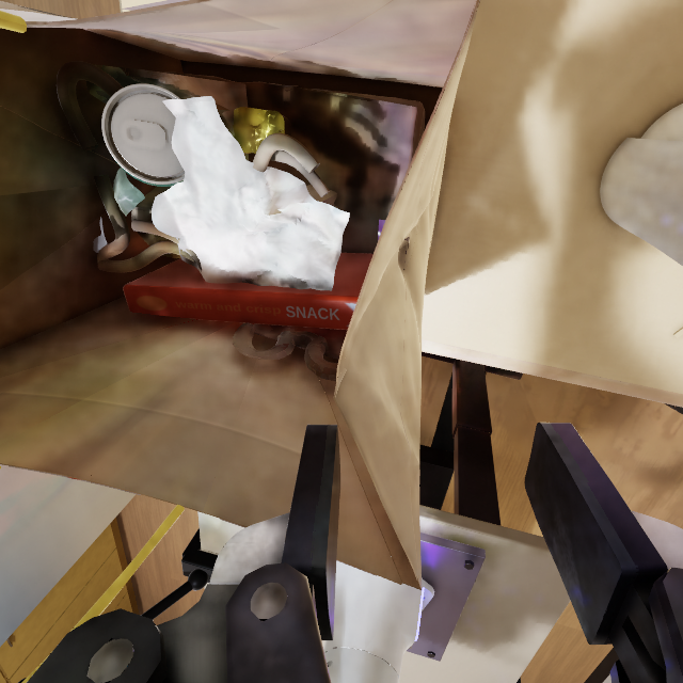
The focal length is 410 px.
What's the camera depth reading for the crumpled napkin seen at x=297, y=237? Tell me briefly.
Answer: Maybe 26.9 centimetres.
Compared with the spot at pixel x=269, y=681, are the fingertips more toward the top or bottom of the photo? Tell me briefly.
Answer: The fingertips are closer to the top edge than the spot at pixel x=269, y=681.
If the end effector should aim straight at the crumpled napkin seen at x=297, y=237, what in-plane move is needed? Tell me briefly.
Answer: Jog 6.3 centimetres left and 0.6 centimetres up.
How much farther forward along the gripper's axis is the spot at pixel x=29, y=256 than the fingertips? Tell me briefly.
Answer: Around 18.2 centimetres forward.
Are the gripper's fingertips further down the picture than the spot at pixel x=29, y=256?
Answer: Yes.
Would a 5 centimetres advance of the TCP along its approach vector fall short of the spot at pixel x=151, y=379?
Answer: yes
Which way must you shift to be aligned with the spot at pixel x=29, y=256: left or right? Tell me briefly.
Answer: Easy: left.
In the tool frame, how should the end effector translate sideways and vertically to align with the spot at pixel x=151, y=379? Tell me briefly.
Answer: It's 14.2 centimetres left and 5.9 centimetres down.
